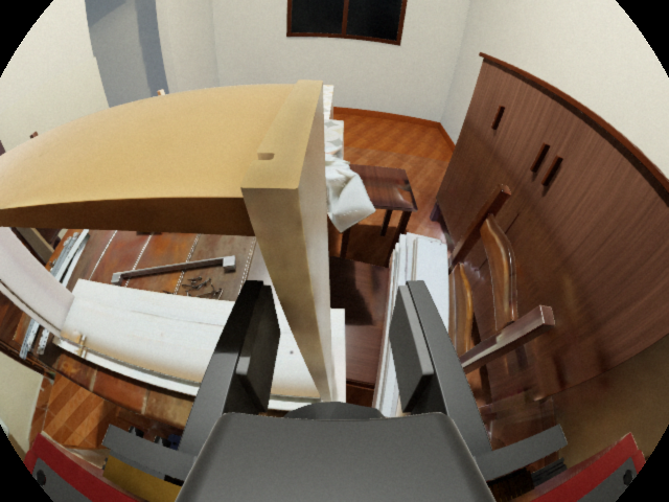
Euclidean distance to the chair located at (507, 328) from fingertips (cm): 42.9
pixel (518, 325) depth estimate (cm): 34.6
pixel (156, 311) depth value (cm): 36.4
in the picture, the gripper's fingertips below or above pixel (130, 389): above
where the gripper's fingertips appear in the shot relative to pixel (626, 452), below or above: above
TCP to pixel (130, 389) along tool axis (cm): 5.2
